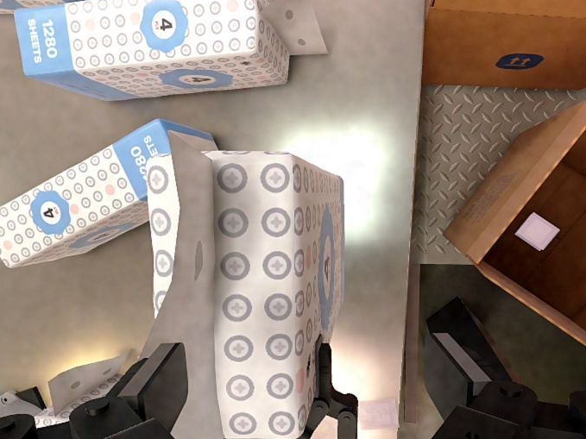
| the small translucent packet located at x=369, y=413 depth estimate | 25.6 inches |
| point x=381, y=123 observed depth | 24.4 inches |
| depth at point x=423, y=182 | 35.9 inches |
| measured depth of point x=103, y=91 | 25.5 inches |
